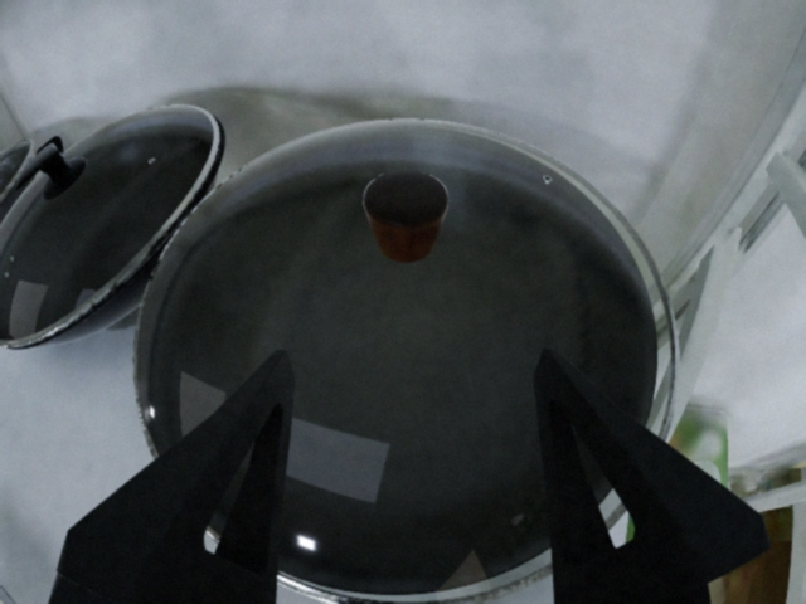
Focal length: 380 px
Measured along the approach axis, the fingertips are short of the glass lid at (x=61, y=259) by 10.4 cm.
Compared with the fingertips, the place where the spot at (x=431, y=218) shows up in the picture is higher.
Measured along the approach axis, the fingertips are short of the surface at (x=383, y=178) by 8.8 cm.
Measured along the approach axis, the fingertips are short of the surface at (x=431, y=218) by 6.4 cm.
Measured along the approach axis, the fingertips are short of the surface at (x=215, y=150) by 23.2 cm.
